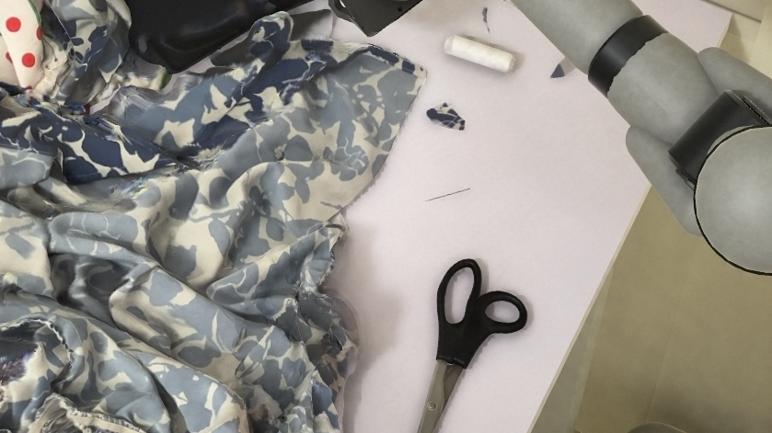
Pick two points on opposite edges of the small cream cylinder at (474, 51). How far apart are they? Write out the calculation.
True size: about 5.9 cm
Edge pixels: (445, 42), (514, 65)
Size in the image = sqrt((514 - 445)^2 + (65 - 42)^2) = 73 px
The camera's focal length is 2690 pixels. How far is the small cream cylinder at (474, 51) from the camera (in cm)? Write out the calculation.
Distance from the camera = focal length * true size / size in the image = 2690 * 5.9 / 73 = 217.4 cm
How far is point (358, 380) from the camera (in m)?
2.02
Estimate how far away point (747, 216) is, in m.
1.52
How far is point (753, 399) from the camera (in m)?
2.67
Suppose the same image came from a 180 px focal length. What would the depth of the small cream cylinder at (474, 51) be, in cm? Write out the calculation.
Distance from the camera = focal length * true size / size in the image = 180 * 5.9 / 73 = 14.5 cm
